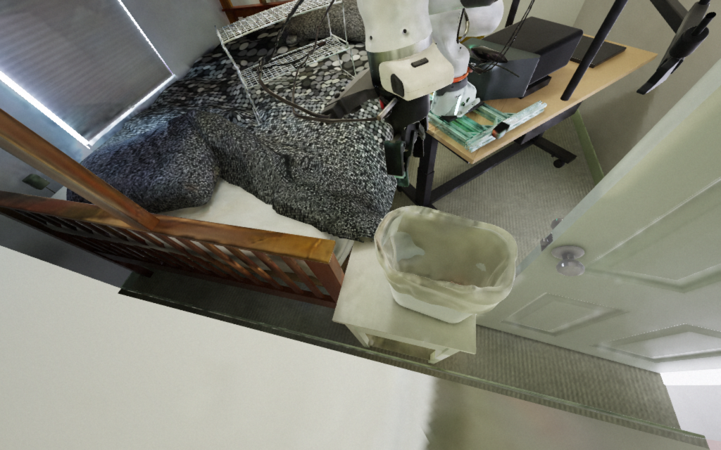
Edge to edge, the lined bin seen at (428, 252) spans 25.9 centimetres.
The lined bin seen at (428, 252) lies at roughly 67.0 centimetres from the camera.
